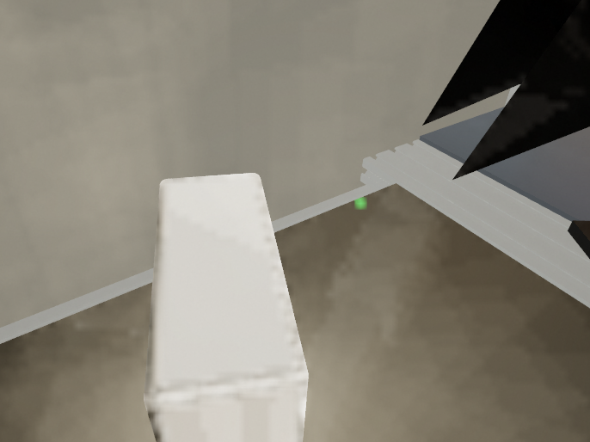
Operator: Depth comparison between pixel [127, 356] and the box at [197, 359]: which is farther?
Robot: The more distant is pixel [127, 356].
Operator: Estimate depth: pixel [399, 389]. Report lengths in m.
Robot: Roughly 0.280 meters from the viewpoint.
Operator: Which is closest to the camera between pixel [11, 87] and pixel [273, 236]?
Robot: Should be pixel [273, 236].
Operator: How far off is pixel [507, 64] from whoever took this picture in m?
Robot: It's roughly 0.248 meters from the lens.
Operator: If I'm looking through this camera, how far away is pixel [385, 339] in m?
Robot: The camera is 0.310 meters from pixel [385, 339].
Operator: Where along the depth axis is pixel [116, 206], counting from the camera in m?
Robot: About 0.360 meters from the camera.
